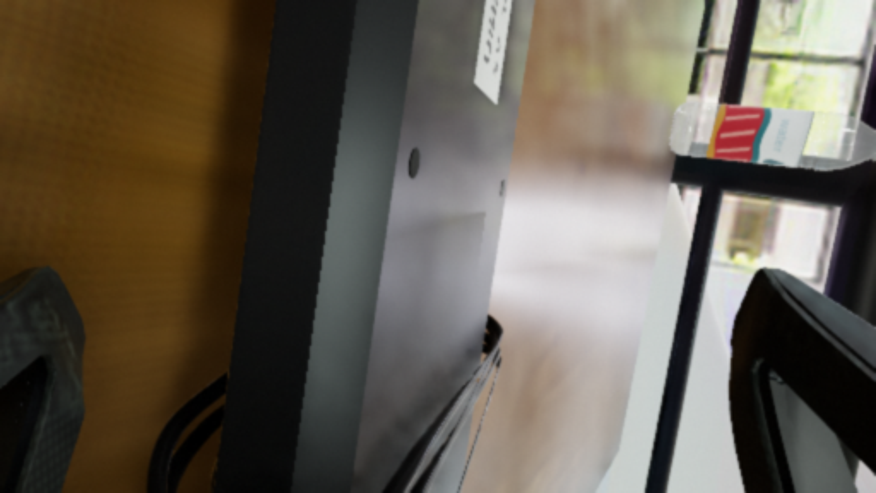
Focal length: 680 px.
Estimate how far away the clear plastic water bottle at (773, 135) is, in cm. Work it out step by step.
Real size ~ 6.1 cm
Opposite edges: (771, 164), (776, 108)
Size in the image = sqrt((776 - 771)**2 + (164 - 108)**2) = 56 px
Depth = focal length * real size / size in the image = 680 * 6.1 / 56 = 74.1 cm
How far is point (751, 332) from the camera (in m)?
0.091
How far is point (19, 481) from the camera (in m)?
0.084
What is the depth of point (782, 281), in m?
0.089
